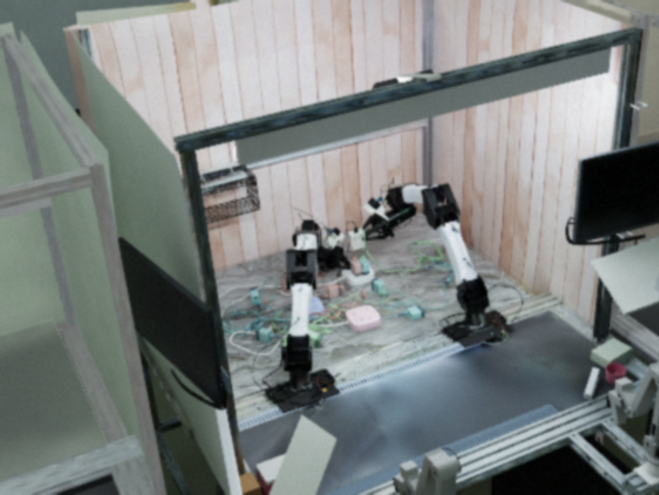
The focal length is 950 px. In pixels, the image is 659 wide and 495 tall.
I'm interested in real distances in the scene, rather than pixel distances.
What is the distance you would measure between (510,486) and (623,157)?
1.26m

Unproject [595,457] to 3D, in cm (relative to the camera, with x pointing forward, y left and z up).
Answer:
(248.1, -68.8, -54.2)

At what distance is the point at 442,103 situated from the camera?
89.39 inches

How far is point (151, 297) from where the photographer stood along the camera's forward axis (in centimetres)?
214.3

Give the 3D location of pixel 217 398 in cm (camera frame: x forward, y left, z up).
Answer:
(203.1, 23.9, -32.1)

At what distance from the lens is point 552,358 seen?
9.357ft

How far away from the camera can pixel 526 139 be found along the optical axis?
10.110 ft

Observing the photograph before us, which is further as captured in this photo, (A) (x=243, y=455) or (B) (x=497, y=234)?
(B) (x=497, y=234)

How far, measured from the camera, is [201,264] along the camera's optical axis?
2.14 m

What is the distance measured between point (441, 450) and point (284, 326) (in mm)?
1021

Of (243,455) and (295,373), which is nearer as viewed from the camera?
(243,455)

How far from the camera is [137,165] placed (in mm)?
2407

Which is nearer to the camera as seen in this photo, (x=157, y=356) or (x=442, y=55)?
(x=157, y=356)

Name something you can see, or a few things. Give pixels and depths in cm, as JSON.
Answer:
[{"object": "black wire basket", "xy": [234, 186], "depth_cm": 315.8}, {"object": "pale box", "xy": [615, 355], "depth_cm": 278.8}, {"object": "pink power strip", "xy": [357, 319], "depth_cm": 303.1}]

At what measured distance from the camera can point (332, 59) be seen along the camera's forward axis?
130.34 inches

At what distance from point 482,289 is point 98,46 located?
4.580 feet

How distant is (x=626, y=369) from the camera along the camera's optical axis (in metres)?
2.79

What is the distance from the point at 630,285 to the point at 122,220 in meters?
1.47
